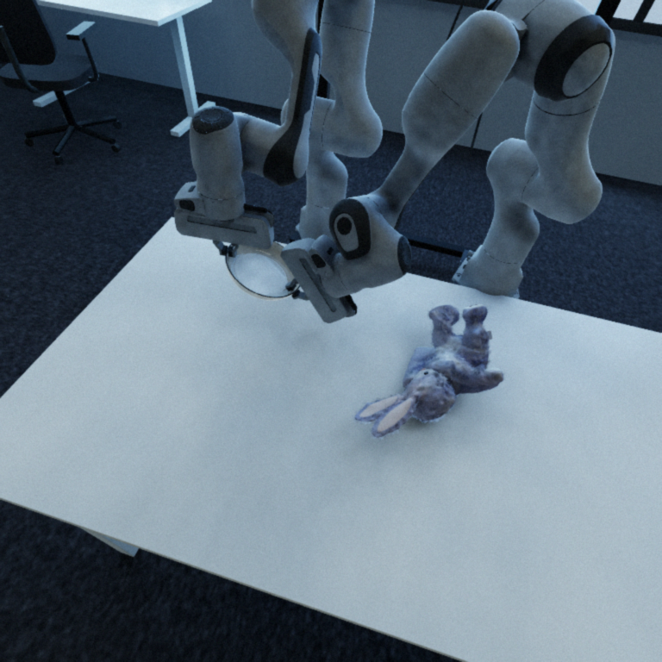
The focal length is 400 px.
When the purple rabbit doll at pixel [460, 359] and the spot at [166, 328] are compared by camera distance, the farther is the spot at [166, 328].
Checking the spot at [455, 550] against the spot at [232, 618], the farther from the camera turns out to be the spot at [232, 618].
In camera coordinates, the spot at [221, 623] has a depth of 1178 millimeters.
